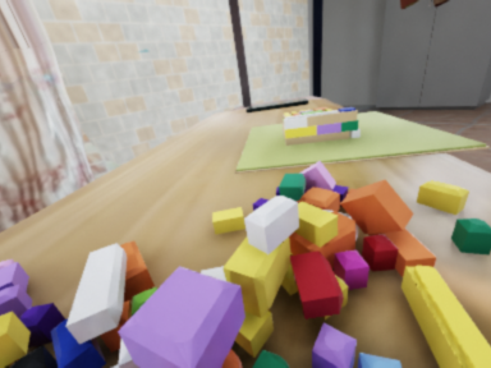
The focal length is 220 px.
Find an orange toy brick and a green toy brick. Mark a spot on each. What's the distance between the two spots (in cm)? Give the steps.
Orange toy brick: pixel (388, 210), depth ≈ 7.6 cm
Green toy brick: pixel (475, 234), depth ≈ 7.8 cm
Gap in the image plane ≈ 3.4 cm
Depth gap = 7.8 − 7.6 = 0.2 cm
Straight-line distance = √(gap in the image plane² + depth gap²) = √(3.4² + 0.2²) = 3.4 cm
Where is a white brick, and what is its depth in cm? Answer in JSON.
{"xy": [91, 316], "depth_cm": 5.9}
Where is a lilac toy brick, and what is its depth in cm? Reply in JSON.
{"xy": [202, 332], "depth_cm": 3.5}
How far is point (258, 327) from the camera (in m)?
0.06
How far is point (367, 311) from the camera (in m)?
0.07
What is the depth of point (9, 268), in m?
0.10
